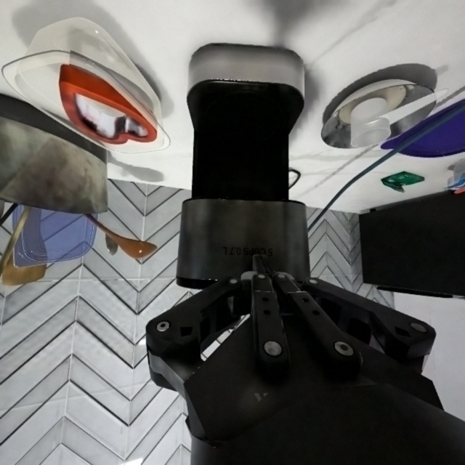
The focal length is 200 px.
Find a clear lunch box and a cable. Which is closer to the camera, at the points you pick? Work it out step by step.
Clear lunch box: pixel (19, 75), depth ~ 19.4 cm
Cable: pixel (396, 150), depth ~ 33.2 cm
Compare the depths: 19.4 < 33.2
Closer: clear lunch box
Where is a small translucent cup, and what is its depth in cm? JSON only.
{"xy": [372, 131], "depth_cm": 30.6}
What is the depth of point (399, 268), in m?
0.729
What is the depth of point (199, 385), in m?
0.063
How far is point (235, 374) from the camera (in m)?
0.066
